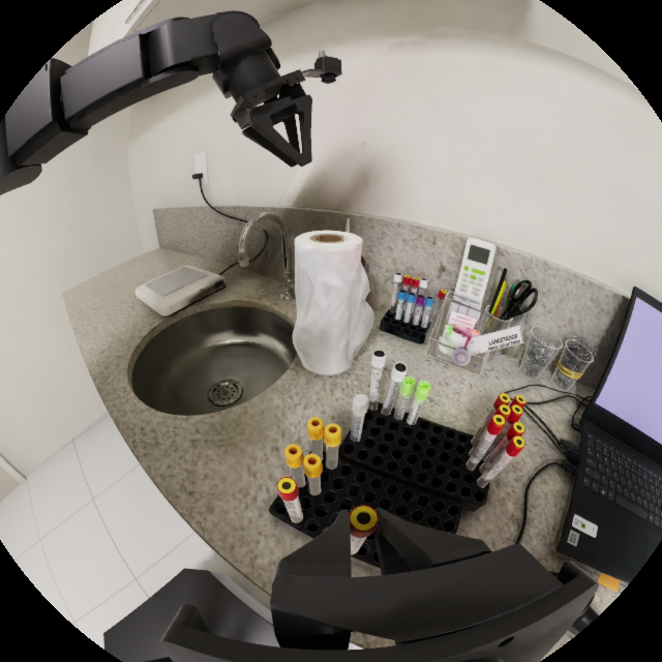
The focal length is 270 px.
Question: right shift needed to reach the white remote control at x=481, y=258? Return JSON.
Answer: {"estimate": true}

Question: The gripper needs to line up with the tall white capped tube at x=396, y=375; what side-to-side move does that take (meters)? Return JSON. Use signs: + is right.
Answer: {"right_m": 0.05}

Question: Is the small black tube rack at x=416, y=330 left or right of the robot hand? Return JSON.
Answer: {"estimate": "right"}

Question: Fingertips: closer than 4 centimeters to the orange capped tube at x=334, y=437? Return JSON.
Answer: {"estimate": false}

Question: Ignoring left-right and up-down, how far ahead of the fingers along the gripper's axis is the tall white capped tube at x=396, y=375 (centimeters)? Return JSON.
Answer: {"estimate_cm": 16}

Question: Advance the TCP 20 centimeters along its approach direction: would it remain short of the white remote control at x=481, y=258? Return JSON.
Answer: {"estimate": true}

